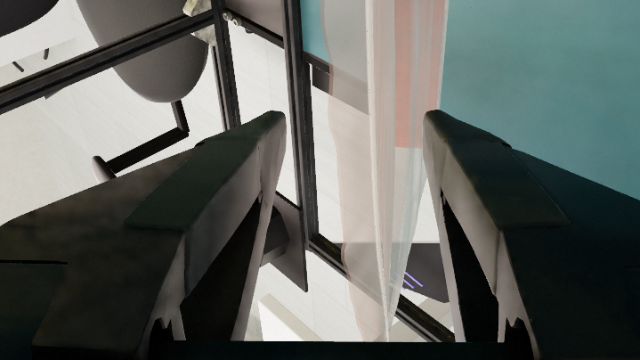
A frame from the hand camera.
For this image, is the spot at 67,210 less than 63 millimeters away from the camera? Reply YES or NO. NO.
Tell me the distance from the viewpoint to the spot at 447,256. 143 millimeters.
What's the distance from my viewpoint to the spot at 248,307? 140 millimeters.
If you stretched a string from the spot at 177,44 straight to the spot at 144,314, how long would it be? 1641 millimeters.
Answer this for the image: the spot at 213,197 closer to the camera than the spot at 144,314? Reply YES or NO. NO.
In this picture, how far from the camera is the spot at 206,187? 112 millimeters.
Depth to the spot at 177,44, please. 1664 millimeters.
